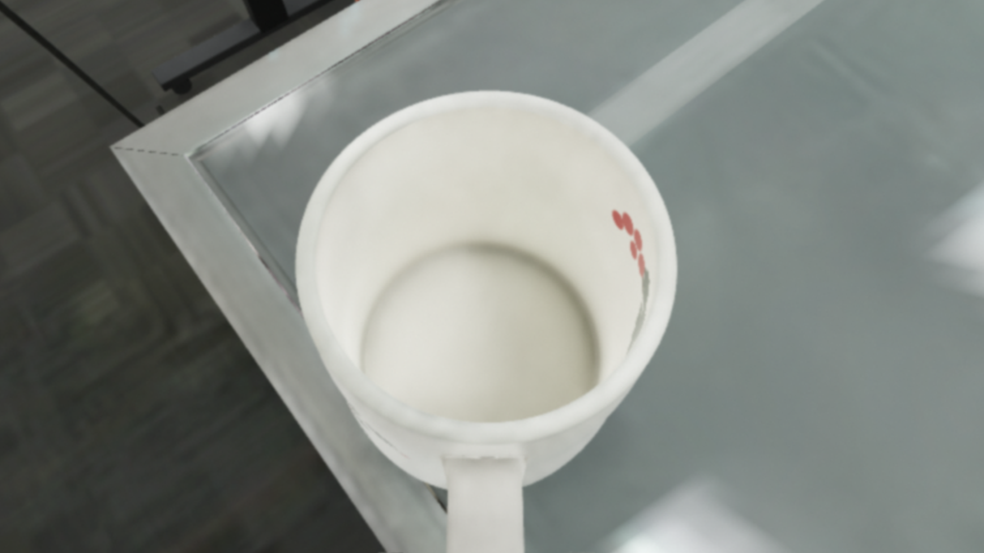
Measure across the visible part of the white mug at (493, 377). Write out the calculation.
Real size ≈ 7.9 cm
Opposite edges: (364, 431), (673, 304)
Size in pixels = sqrt((673 - 364)^2 + (431 - 304)^2) = 334 px
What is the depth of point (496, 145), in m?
0.183
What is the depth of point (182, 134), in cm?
28.3
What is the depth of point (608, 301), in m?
0.210
